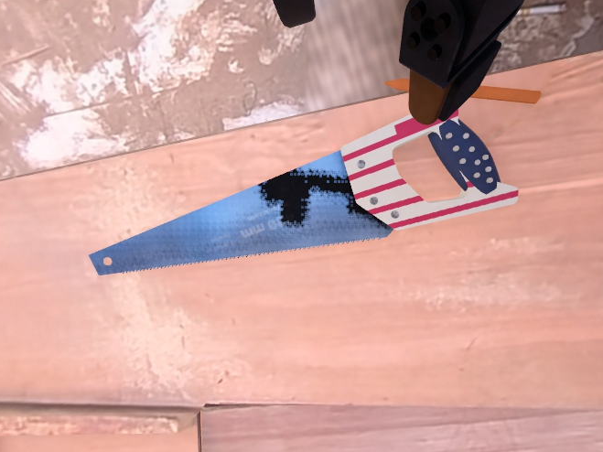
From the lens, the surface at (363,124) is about 261 millimetres away.
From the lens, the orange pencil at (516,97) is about 218 millimetres away.
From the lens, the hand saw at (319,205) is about 274 millimetres away.
